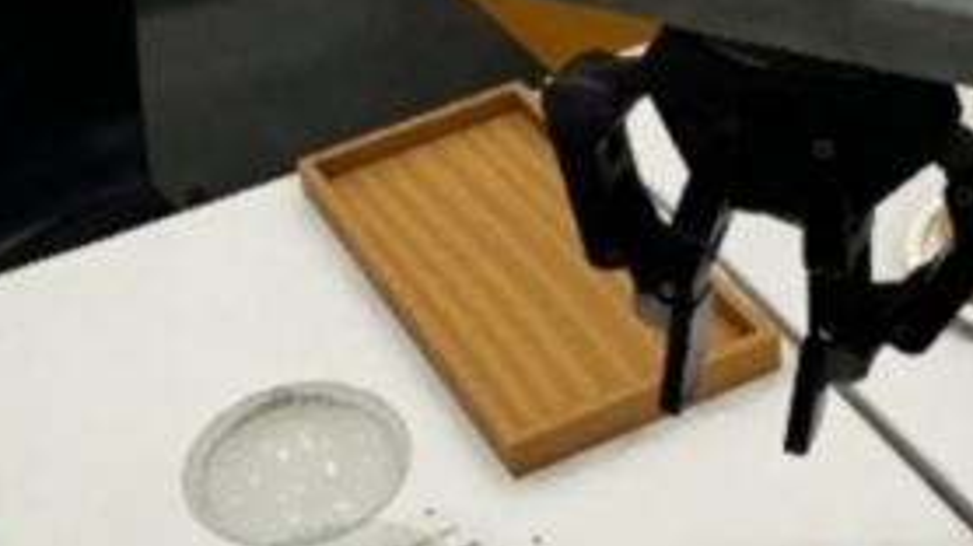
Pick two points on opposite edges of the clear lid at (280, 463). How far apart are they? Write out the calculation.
True size ≈ 12.1 cm
Opposite edges: (182, 491), (405, 430)
Apparent size = sqrt((405 - 182)^2 + (491 - 430)^2) = 231 px
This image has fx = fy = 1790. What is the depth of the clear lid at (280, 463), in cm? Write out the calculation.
Distance = focal length * true size / apparent size = 1790 * 12.1 / 231 = 93.8 cm
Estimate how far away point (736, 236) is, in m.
1.058
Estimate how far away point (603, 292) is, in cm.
102.3
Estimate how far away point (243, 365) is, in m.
1.035
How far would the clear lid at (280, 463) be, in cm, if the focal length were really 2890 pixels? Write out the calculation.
Distance = focal length * true size / apparent size = 2890 * 12.1 / 231 = 151.4 cm
